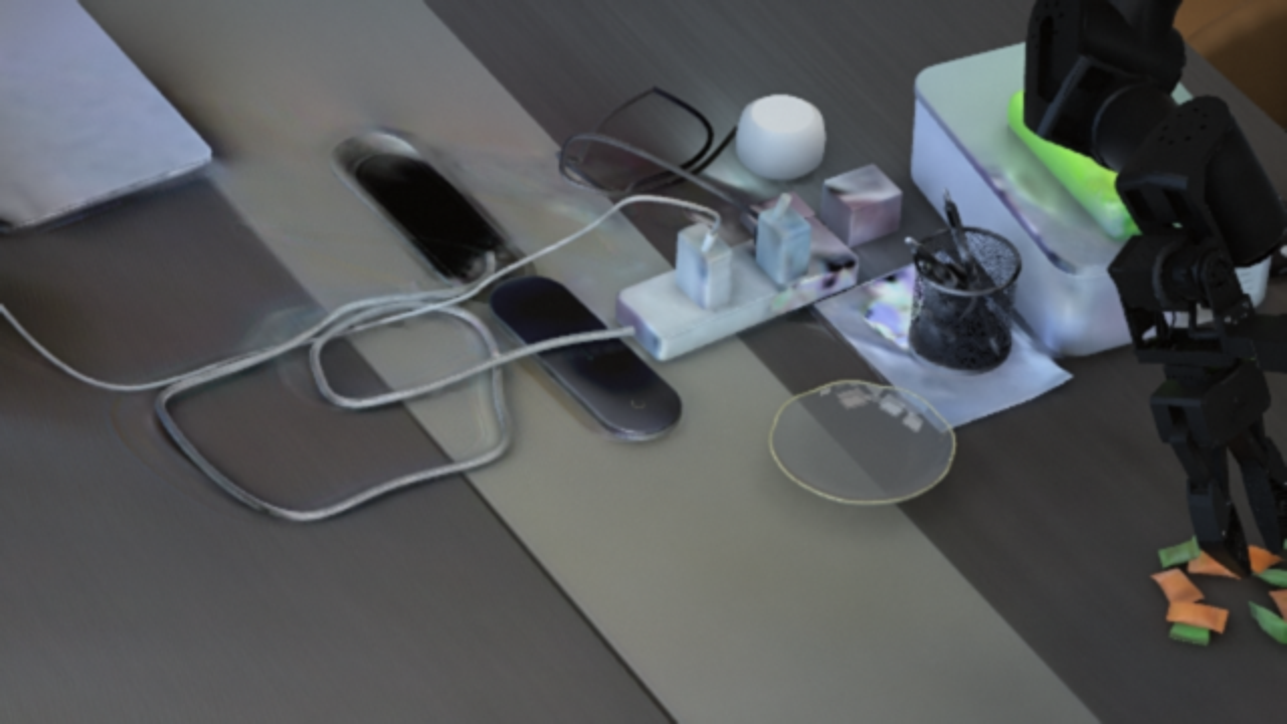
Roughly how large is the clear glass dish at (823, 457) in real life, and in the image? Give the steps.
Real size ≈ 15.2 cm
Edges: (772, 427), (950, 461)
Size in the image = √((950 - 772)² + (461 - 427)²) = 181 px
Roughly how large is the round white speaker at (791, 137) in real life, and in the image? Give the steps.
Real size ≈ 8.1 cm
Edges: (736, 137), (826, 137)
Size in the image = 826 - 736 = 90 px
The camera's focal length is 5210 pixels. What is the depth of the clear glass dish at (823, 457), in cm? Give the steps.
Depth = focal length · real size / size in the image = 5210 · 15.2 / 181 = 437.5 cm
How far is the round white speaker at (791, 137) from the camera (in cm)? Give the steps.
Depth = focal length · real size / size in the image = 5210 · 8.1 / 90 = 468.9 cm
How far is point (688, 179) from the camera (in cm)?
464.9
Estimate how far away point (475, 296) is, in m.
4.510
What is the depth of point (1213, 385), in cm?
409.3
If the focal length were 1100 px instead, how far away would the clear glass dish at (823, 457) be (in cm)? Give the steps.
Depth = focal length · real size / size in the image = 1100 · 15.2 / 181 = 92.4 cm
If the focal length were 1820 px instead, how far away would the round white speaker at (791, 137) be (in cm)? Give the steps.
Depth = focal length · real size / size in the image = 1820 · 8.1 / 90 = 163.8 cm
